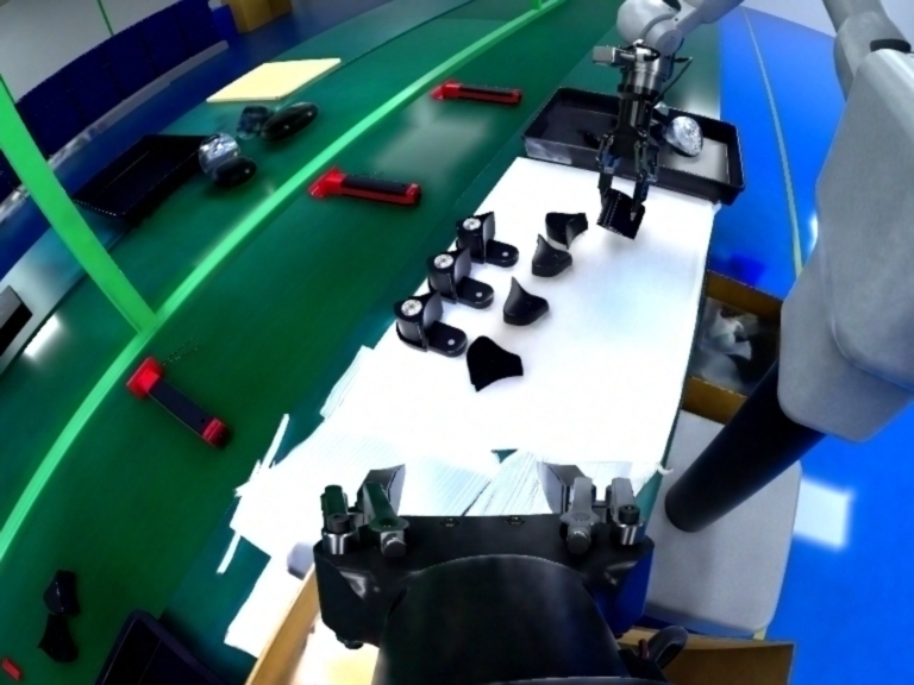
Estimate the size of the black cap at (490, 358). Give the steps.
True span ≈ 6.0 cm
Edges: (482, 335), (498, 379)
Span in pixels = √((498 − 482)² + (379 − 335)²) = 47 px
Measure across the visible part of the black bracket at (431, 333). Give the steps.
True span ≈ 9.2 cm
Edges: (408, 296), (444, 355)
Span in pixels = √((444 − 408)² + (355 − 296)²) = 69 px
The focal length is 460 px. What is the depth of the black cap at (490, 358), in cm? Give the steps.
Depth = focal length × true span / span in pixels = 460 × 6.0 / 47 = 58.7 cm
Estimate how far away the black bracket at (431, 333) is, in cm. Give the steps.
Depth = focal length × true span / span in pixels = 460 × 9.2 / 69 = 61.3 cm
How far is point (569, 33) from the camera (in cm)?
149.9
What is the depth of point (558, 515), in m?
0.134
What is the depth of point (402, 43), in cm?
154.1
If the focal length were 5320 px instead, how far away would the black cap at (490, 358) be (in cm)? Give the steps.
Depth = focal length × true span / span in pixels = 5320 × 6.0 / 47 = 679.1 cm
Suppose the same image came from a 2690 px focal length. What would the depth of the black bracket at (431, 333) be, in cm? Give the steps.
Depth = focal length × true span / span in pixels = 2690 × 9.2 / 69 = 358.7 cm
